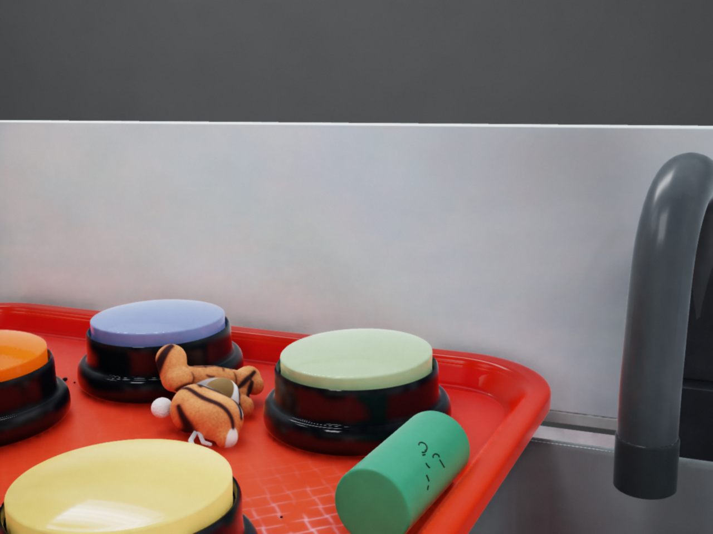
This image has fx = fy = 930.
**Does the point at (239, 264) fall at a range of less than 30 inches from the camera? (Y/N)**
Y

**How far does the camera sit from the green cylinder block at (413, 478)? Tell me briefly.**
It's 12.7 inches away.

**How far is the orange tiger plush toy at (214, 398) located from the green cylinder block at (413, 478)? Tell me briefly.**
About 4.9 inches apart.

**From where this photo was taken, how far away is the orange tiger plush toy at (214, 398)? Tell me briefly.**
I'd say 16.3 inches.

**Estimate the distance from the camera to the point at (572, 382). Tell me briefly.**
Looks like 19.1 inches.

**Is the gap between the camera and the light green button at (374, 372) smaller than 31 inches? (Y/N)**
Y

